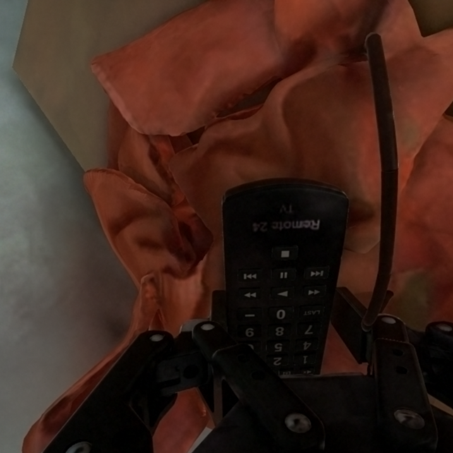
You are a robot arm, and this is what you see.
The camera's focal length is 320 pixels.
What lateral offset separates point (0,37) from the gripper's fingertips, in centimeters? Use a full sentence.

The lateral shift required before the jaws line up with point (0,37) is 28.4 centimeters left.

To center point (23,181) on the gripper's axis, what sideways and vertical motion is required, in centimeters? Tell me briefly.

Shift 24.0 centimeters left and 5.4 centimeters up.

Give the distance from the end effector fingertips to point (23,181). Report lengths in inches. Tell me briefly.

Right now, point (23,181) is 12.3 inches from the gripper tips.

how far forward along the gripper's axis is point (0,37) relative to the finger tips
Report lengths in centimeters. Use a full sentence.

Only counting the approach direction, point (0,37) is forward of the fingertip plane by 26.8 centimeters.

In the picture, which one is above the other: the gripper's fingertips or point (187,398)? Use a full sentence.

In the picture, the gripper's fingertips are above point (187,398).

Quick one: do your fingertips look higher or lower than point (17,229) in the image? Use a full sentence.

The fingertips are lower in the image.

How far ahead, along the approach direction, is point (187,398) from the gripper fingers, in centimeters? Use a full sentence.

Depth-wise, along the approach, point (187,398) lies in front of the fingers by 2.0 centimeters.

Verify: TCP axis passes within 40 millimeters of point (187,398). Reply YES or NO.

NO

